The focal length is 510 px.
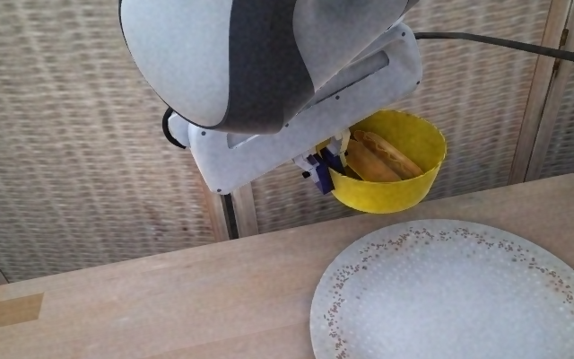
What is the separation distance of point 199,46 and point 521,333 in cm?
40.6

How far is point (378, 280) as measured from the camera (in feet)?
1.667

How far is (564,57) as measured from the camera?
1.163 feet

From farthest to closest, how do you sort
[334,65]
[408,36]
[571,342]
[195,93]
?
[571,342] → [408,36] → [334,65] → [195,93]

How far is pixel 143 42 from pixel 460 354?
1.245 feet

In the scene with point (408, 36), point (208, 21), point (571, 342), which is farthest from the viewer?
point (571, 342)

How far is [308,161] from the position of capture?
17.47 inches

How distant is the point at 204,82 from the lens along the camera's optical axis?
0.645 feet

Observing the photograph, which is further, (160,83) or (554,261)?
(554,261)

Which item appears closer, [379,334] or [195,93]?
[195,93]

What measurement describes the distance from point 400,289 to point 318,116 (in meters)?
0.207

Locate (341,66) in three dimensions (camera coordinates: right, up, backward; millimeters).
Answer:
(25, 52, -234)

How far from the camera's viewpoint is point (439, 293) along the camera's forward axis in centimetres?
49.3

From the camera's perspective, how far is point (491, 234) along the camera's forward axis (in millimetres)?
528

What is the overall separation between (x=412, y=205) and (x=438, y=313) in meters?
0.107

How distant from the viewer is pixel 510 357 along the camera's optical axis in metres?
0.436

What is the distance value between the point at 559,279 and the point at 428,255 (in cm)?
12.2

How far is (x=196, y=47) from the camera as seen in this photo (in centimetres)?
18.6

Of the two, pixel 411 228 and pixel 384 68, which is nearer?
pixel 384 68

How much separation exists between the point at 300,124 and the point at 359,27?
182 millimetres

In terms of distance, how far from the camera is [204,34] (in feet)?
0.592

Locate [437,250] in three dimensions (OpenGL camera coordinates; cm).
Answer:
(15.7, -7.4, -52.8)

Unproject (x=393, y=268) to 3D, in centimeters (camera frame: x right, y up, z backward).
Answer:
(10.9, -9.1, -51.8)
